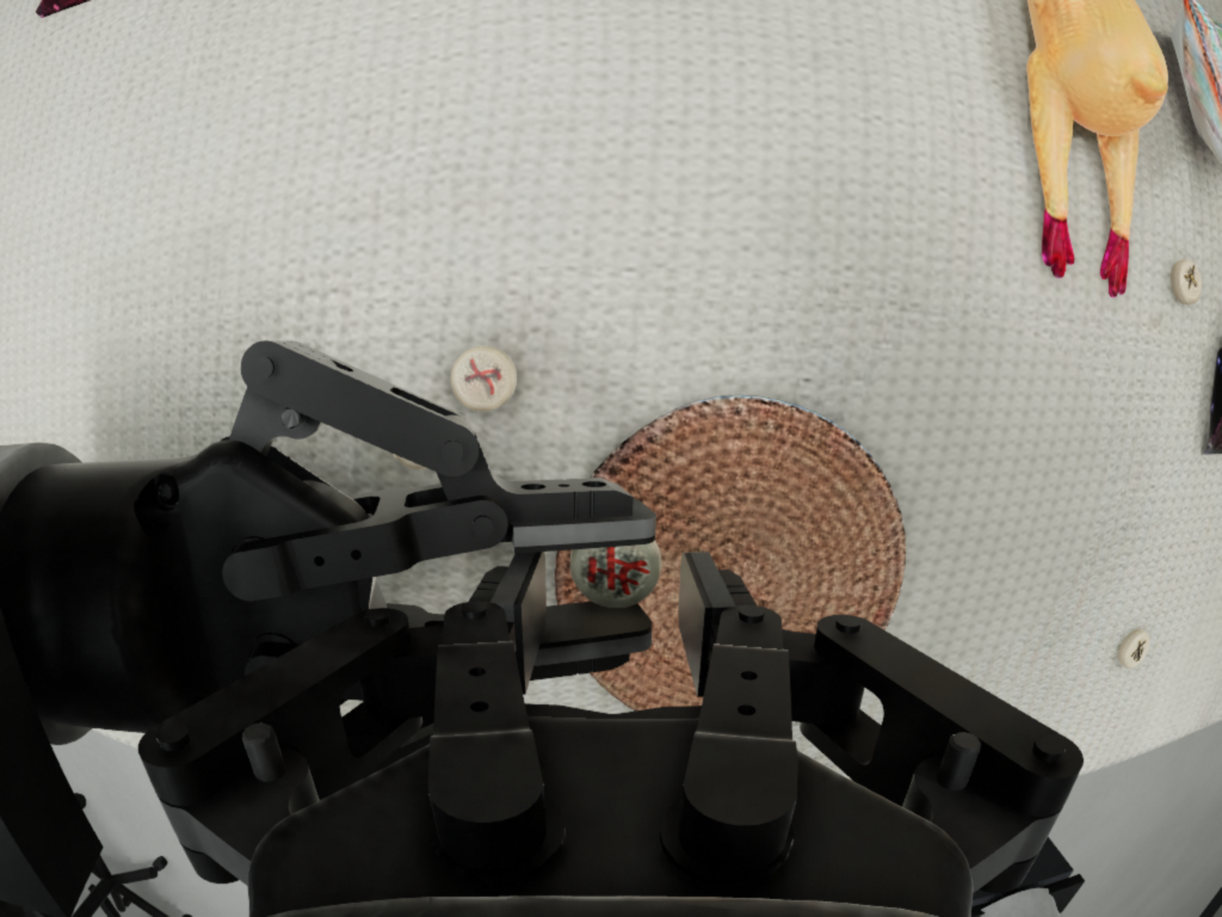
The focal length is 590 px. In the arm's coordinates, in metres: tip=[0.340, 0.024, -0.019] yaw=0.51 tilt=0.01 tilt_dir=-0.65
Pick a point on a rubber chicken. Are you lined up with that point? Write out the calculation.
Rubber chicken: pixel (1080, 47)
Where the gripper would land: (612, 571)
Gap right in the image ≈ 0.200 m
Gap up in the image ≈ 0.211 m
Image right, in the arm's axes = (cos(yaw), sin(yaw)) = (cos(0.51), sin(0.51)) = (0.873, 0.488)
Image up, in the arm's axes = (-sin(yaw), cos(yaw)) = (-0.488, 0.873)
Move = gap right * image right + gap up * image up = 0.200 * (0.873, 0.488) + 0.211 * (-0.488, 0.873) = (0.072, 0.282) m
Target = tip + move = (0.340, 0.024) + (0.072, 0.282) = (0.412, 0.306) m
Distance to move = sqrt(0.072^2 + 0.282^2) = 0.291 m
Lined up (within 0.02 m)? 0.291 >= 0.02, so no
